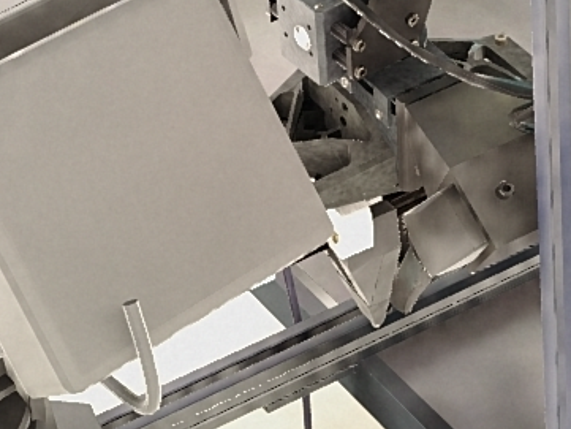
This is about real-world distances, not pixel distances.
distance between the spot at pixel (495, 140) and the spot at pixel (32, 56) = 257 millimetres
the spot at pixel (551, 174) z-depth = 581 millimetres
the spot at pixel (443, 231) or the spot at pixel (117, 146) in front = the spot at pixel (117, 146)
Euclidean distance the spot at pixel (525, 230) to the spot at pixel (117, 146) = 236 millimetres
